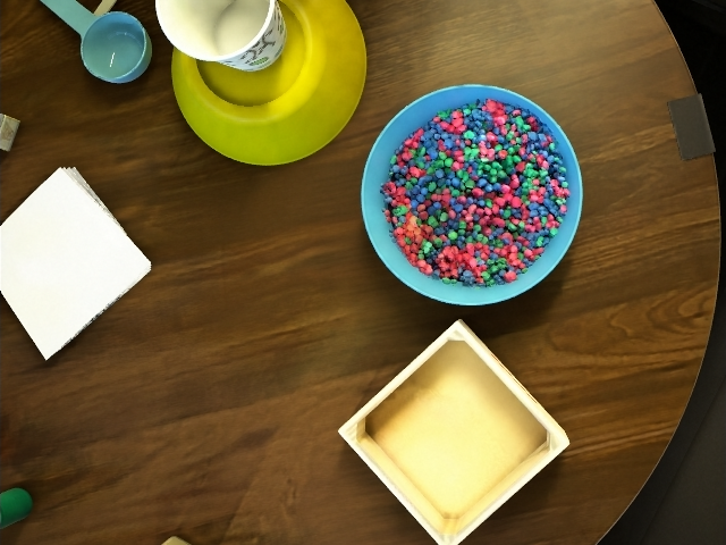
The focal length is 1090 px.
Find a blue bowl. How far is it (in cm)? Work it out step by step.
Location: (374, 165)
Edges: (393, 273), (550, 116)
Size in the image = √((550 − 393)² + (273 − 116)²) = 222 px
Real size ≈ 17.6 cm
Depth = focal length × real size ÷ size in the image = 1090 × 17.6 ÷ 222 = 86.4 cm
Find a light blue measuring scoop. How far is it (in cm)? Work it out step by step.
Location: (126, 40)
Edges: (80, 44), (126, 12)
Size in the image = √((126 − 80)² + (44 − 12)²) = 56 px
Real size ≈ 4.9 cm
Depth = focal length × real size ÷ size in the image = 1090 × 4.9 ÷ 56 = 95.4 cm
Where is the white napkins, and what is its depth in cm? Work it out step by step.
Location: (45, 273)
Edges: (6, 301), (113, 216)
Size in the image = √((113 − 6)² + (301 − 216)²) = 137 px
Real size ≈ 12.2 cm
Depth = focal length × real size ÷ size in the image = 1090 × 12.2 ÷ 137 = 97.1 cm
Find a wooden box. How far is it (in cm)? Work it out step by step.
Location: (453, 441)
Edges: (392, 493), (516, 379)
Size in the image = √((516 − 392)² + (493 − 379)²) = 168 px
Real size ≈ 13.5 cm
Depth = focal length × real size ÷ size in the image = 1090 × 13.5 ÷ 168 = 87.6 cm
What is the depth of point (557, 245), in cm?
86.5
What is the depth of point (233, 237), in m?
0.957
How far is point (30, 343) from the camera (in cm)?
98.1
